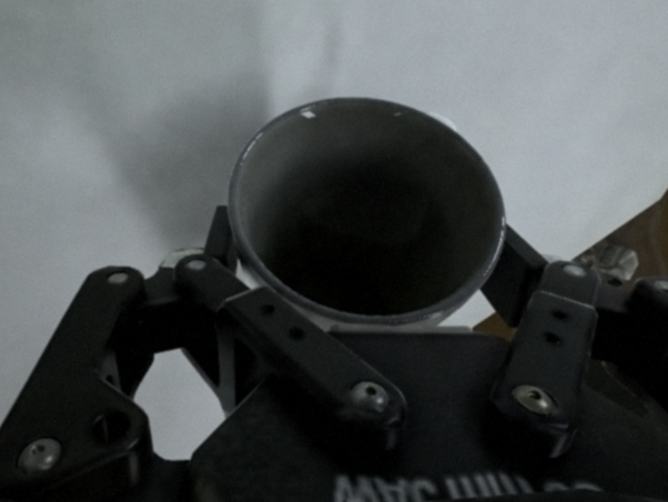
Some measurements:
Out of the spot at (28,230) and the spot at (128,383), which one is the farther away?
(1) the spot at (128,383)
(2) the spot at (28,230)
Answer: 2
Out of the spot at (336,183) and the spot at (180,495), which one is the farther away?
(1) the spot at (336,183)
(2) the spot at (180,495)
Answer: 1
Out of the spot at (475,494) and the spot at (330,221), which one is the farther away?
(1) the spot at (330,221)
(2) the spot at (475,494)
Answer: 1
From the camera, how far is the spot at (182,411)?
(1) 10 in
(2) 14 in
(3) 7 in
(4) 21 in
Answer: 2
